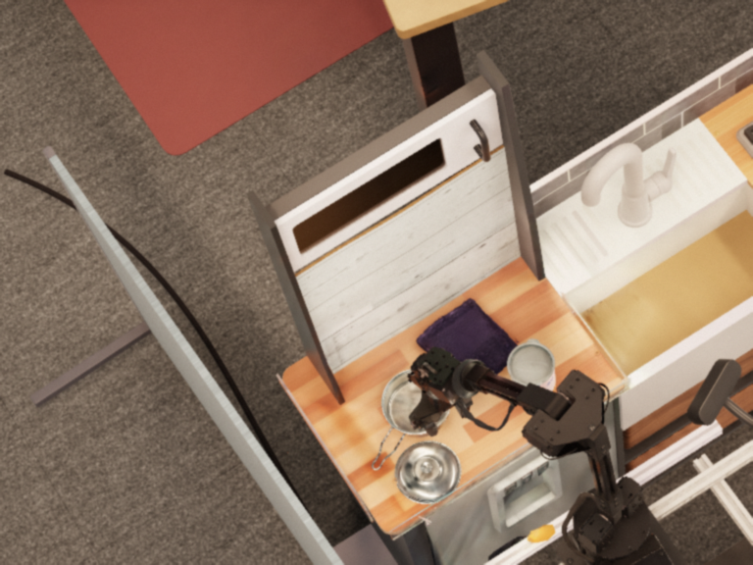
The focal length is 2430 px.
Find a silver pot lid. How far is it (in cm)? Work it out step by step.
Pixel: (426, 475)
Edge pixels: (399, 488), (455, 453)
Size in pixels = √((455 − 399)² + (488 − 453)²) = 66 px
Real size ≈ 9.1 cm
Distance from the camera = focal length × real size ÷ size in pixels = 2430 × 9.1 ÷ 66 = 335.0 cm
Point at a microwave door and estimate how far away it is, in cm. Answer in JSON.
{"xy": [354, 195], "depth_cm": 299.5}
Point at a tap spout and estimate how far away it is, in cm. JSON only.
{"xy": [628, 150], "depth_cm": 323.0}
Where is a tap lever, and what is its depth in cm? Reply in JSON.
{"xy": [665, 186], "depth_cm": 338.2}
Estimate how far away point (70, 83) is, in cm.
423.2
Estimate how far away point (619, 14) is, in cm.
416.1
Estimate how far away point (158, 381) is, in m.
3.983
